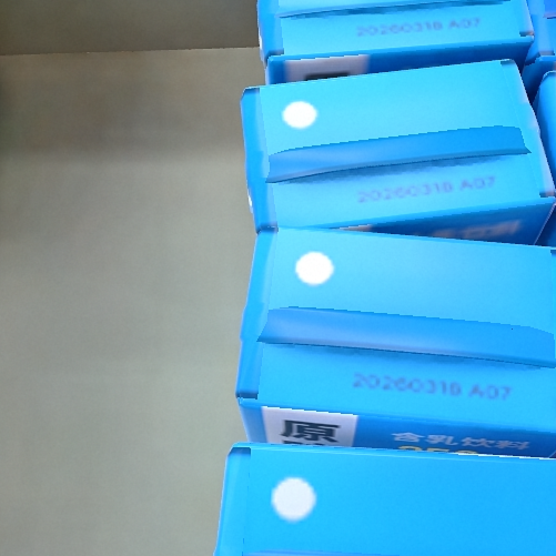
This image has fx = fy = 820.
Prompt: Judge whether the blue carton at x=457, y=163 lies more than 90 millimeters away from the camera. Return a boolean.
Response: true

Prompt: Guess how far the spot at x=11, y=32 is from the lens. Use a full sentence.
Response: The estimated depth of the spot at x=11, y=32 from the camera is 316 millimeters.

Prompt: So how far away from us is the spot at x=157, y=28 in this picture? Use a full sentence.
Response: The spot at x=157, y=28 has a depth from the camera of 315 millimeters.

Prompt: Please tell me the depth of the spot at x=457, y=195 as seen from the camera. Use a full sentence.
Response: Seen from the camera, the spot at x=457, y=195 lies at a depth of 170 millimeters.

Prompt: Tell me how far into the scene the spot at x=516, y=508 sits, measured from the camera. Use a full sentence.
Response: Along the camera's viewing axis, the spot at x=516, y=508 is 141 millimeters out.

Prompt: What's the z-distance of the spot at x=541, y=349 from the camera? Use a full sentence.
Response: The spot at x=541, y=349 appears at a camera distance of 153 millimeters.

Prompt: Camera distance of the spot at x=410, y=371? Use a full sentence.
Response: The depth of the spot at x=410, y=371 is 153 millimeters.

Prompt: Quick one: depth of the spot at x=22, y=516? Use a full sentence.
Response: Looking through the camera, the spot at x=22, y=516 is about 249 millimeters away.

